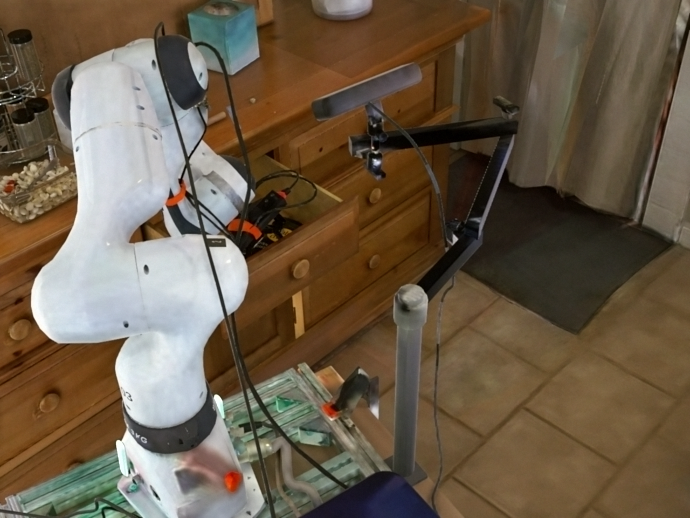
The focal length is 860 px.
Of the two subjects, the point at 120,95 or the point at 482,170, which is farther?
the point at 482,170

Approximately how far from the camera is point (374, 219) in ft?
7.786

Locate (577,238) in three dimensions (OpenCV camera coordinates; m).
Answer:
(0.785, -0.068, 2.895)

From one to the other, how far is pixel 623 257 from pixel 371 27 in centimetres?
120.0

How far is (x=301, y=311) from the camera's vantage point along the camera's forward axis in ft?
7.576

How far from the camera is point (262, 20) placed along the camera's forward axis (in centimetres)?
220.0

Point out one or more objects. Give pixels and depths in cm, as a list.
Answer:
- metal spice rack (17, 145): 176.3 cm
- clear lunch box (19, 202): 152.8 cm
- drawer (386, 248): 248.3 cm

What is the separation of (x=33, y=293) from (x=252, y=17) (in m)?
1.179

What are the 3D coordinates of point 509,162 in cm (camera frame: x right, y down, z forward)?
(60.5, -35.6, 315.9)

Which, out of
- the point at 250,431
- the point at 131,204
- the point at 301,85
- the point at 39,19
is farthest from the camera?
the point at 301,85

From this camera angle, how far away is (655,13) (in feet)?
8.182

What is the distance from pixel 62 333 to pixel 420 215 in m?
1.657

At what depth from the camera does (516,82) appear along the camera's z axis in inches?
117.75

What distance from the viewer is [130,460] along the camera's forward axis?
1.190m

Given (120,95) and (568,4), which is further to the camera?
(568,4)

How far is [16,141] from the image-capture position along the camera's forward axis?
69.94 inches

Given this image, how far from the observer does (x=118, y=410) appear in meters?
1.936

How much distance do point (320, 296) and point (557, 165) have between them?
3.794 ft
